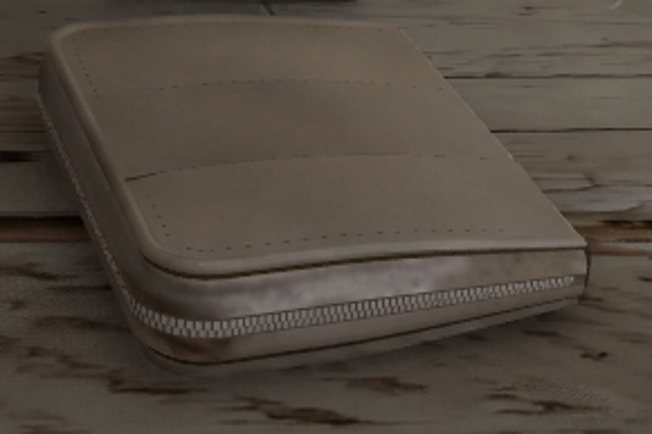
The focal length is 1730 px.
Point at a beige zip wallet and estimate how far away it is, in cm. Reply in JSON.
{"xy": [293, 169], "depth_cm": 34.2}
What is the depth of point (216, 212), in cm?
32.6
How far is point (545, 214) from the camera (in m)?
0.35
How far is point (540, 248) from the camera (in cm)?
34.1
